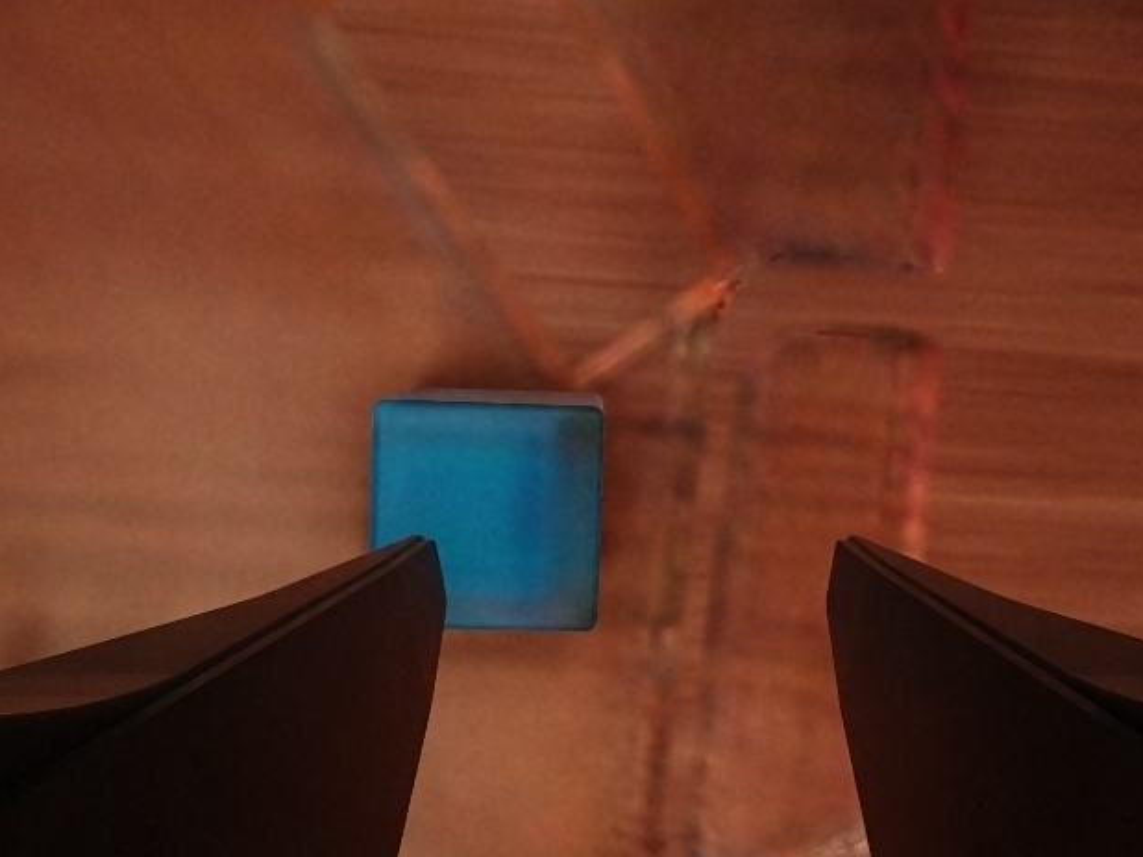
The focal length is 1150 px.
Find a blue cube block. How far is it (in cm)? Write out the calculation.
Position in the image: (496, 469)
Edge pixels: (481, 629), (489, 389)
Size in pixels = √((489 − 481)² + (629 − 389)²) = 240 px
Real size ≈ 3.4 cm
Depth = focal length × real size / size in pixels = 1150 × 3.4 / 240 = 16.3 cm
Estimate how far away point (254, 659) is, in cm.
7.1
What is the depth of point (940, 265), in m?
0.19
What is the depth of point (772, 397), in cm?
18.7
